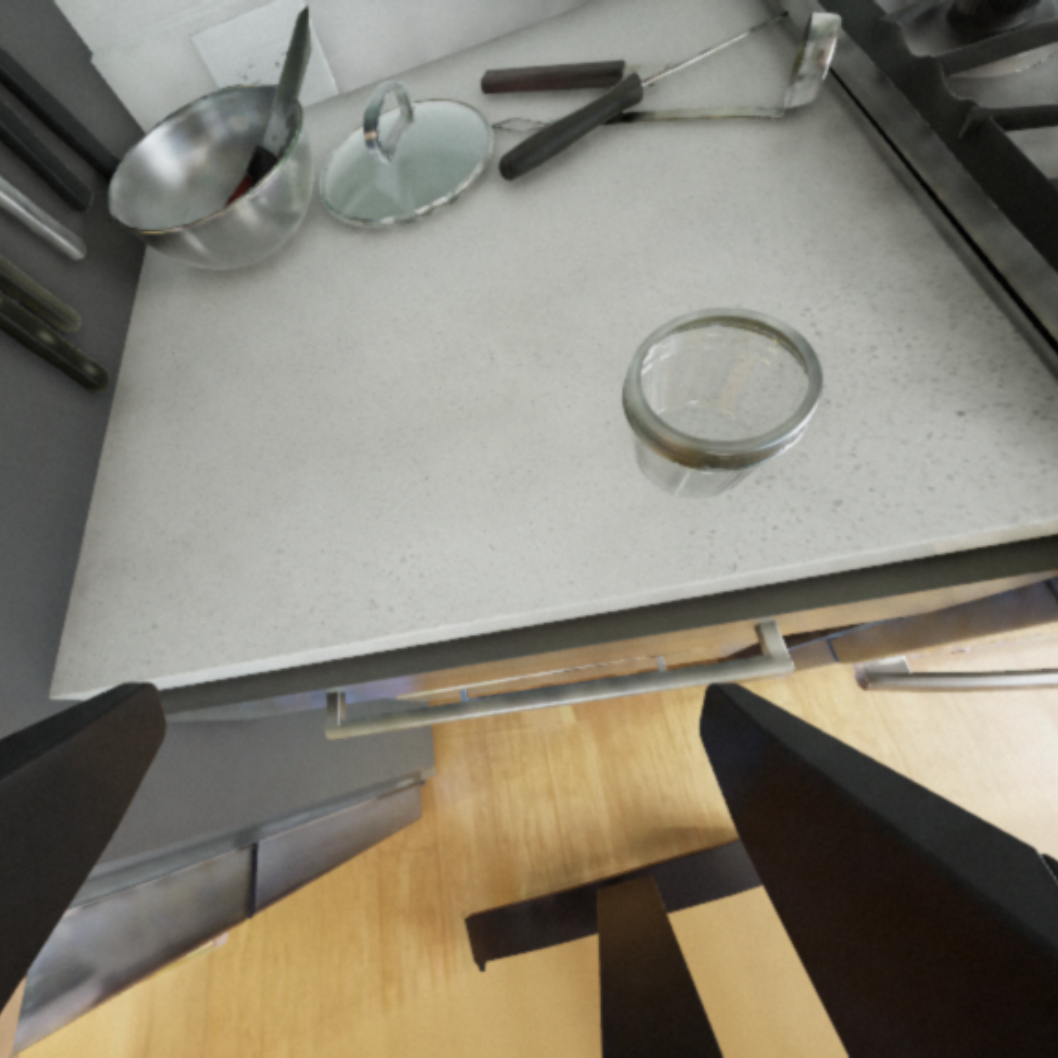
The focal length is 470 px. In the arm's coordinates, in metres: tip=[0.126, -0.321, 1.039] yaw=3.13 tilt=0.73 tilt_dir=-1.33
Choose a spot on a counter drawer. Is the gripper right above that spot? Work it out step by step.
Counter drawer: pixel (561, 645)
Spot straight below the gripper: (574, 715)
Offset right in the image ≈ 0.012 m, ignoring height (the point only appears left of the landing spot because of the viewpoint)
Offset up in the image ≈ 0.042 m
Image right, in the arm's axes = (cos(yaw), sin(yaw)) = (cos(3.13), sin(3.13)) = (-1.000, 0.012)
Image up, in the arm's axes = (-sin(yaw), cos(yaw)) = (-0.012, -1.000)
Move = offset right × image right + offset up × image up = 0.012 × (-1.000, 0.012) + 0.042 × (-0.012, -1.000) = (-0.013, -0.042) m
Target = tip + move = (0.126, -0.321) + (-0.013, -0.042) = (0.113, -0.363) m
Distance to move = √((-0.013)² + (-0.042)²) = 0.044 m
Lined up (within 0.02 m)? 0.044 ≥ 0.02, so no
